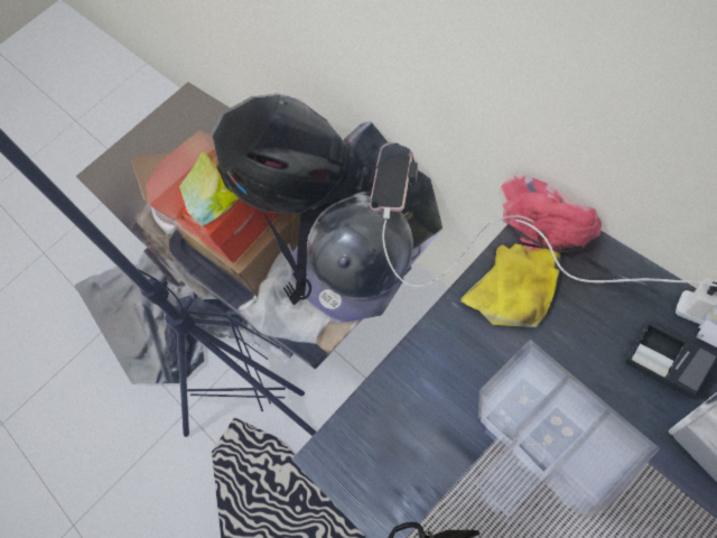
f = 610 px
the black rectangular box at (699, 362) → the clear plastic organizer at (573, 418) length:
26.4 centimetres
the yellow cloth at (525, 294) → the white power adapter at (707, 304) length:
24.2 centimetres
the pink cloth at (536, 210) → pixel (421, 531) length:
54.5 centimetres
